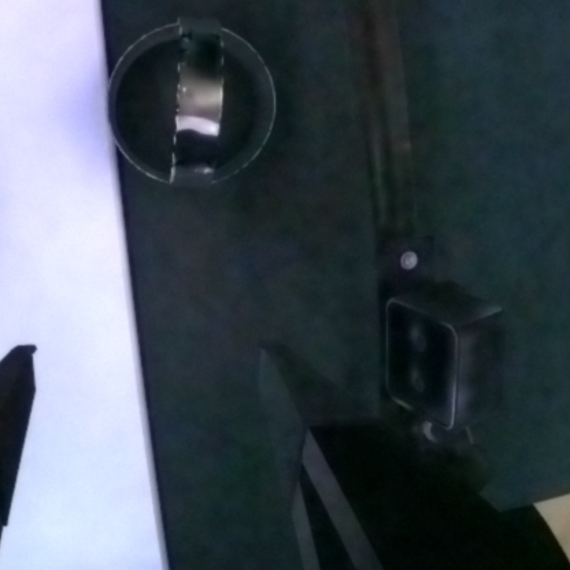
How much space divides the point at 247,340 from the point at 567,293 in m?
0.339

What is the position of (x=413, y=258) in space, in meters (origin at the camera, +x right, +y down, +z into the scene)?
(0.053, -0.010, 0.253)

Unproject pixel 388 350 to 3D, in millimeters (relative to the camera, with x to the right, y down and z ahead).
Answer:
(43, 27, 250)

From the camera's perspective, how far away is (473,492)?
0.278ft

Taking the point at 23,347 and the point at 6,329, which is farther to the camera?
the point at 6,329

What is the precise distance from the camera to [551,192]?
451 mm

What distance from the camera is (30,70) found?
0.198 meters

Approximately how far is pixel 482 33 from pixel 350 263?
26.5cm

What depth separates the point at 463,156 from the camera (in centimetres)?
42.8

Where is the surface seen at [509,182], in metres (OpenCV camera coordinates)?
(0.171, -0.068, 0.440)

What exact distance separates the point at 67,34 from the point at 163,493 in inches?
7.74

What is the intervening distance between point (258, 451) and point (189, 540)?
0.056 meters

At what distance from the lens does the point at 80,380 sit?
232 mm

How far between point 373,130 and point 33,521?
0.221 meters

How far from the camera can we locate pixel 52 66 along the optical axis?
0.199 meters

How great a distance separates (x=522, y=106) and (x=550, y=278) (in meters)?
0.138

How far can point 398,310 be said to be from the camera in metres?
0.240

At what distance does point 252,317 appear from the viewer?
0.806 feet

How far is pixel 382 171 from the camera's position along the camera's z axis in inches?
9.58
